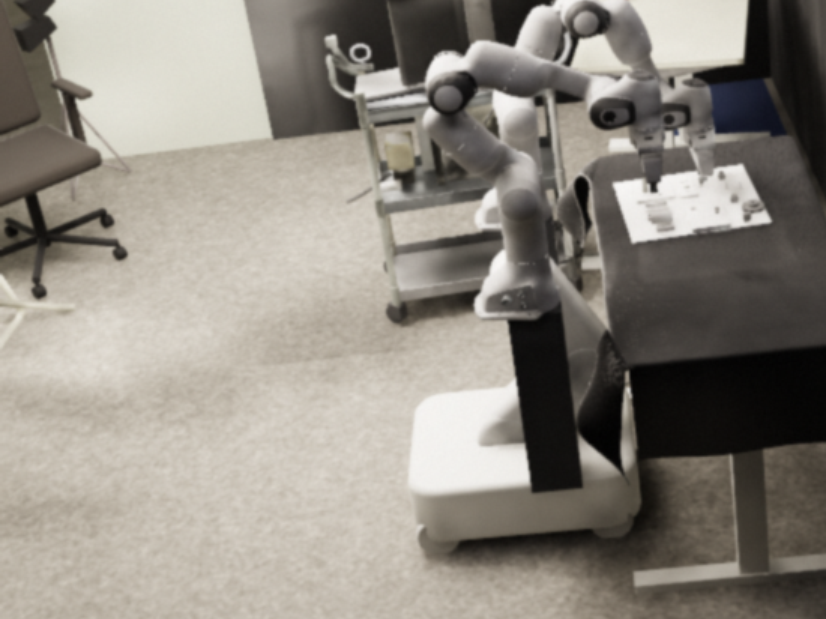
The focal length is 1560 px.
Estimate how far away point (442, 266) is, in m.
5.75
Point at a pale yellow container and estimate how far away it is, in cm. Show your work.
Position in the image: (398, 153)
Edges: (397, 132), (402, 169)
Apparent span = √((402 − 397)² + (169 − 132)²) = 37 px
Real span ≈ 13.6 cm
Distance = focal length × real span ÷ apparent span = 1560 × 13.6 ÷ 37 = 573.4 cm
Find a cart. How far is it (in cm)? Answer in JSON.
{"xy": [455, 184], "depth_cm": 554.4}
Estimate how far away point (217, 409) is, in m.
5.29
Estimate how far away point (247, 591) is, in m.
4.42
